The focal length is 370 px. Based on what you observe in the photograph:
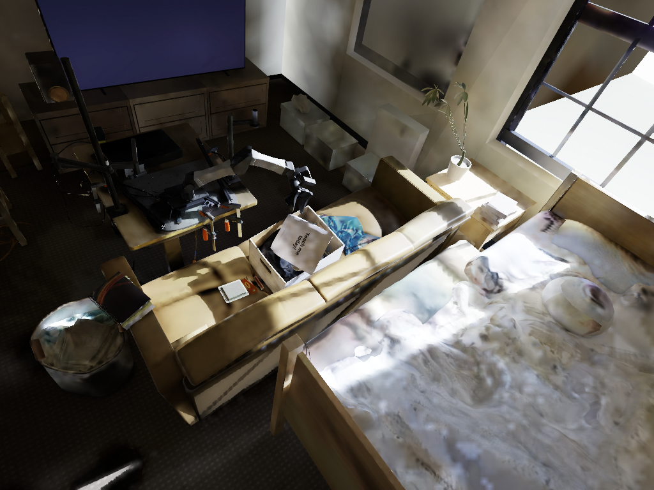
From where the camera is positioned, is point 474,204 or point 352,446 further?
point 474,204

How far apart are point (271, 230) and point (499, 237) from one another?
192.4 cm

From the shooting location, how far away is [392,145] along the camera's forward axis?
10.621 feet

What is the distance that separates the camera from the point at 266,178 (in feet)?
10.778

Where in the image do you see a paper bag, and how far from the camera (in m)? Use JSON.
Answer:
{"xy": [301, 238], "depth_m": 1.873}

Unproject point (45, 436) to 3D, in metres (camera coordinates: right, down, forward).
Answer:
(-1.354, 0.918, 1.764)

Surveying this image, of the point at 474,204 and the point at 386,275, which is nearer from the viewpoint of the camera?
the point at 386,275

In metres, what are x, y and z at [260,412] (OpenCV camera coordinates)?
(-0.364, 0.914, 2.003)

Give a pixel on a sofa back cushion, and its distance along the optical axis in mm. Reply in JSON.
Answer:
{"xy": [271, 312], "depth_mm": 1462}

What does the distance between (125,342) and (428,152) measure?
2.717 metres

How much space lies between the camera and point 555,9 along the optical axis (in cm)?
216.2

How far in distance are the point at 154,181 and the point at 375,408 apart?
160.1 cm

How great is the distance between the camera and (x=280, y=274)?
182.0 centimetres

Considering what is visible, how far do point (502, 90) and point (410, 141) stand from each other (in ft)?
2.502

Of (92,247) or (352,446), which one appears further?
(92,247)

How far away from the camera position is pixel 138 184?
6.459ft

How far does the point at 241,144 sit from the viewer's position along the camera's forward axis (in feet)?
11.641

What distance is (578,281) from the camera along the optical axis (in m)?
1.780

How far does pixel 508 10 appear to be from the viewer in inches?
92.64

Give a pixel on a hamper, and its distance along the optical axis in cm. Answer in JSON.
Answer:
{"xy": [108, 379], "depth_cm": 183.9}
